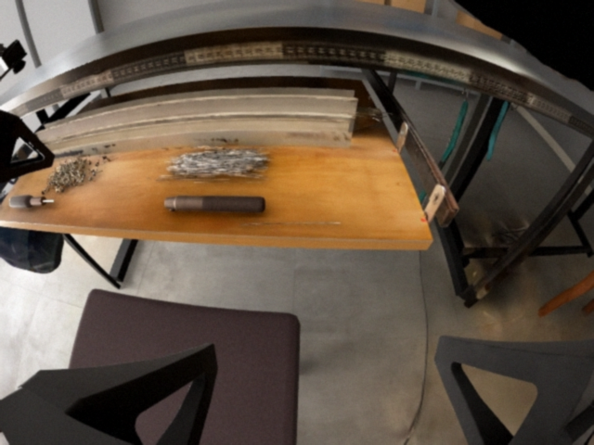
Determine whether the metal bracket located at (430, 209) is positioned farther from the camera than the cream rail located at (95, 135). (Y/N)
N
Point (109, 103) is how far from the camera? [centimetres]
About 39 cm
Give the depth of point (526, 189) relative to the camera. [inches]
About 50 in
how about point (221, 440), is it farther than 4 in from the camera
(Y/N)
Y
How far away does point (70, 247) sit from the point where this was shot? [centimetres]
About 97 cm
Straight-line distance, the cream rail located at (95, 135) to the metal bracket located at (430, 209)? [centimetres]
About 42 cm
